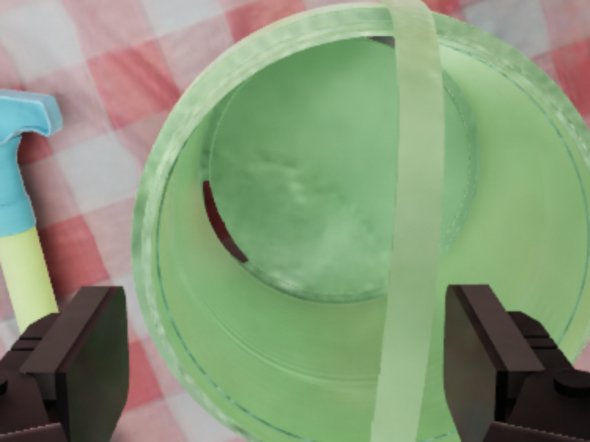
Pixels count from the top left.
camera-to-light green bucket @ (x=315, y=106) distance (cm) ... 35.4
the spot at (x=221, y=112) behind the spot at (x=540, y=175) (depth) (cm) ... 6.0
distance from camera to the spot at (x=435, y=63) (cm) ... 19.3
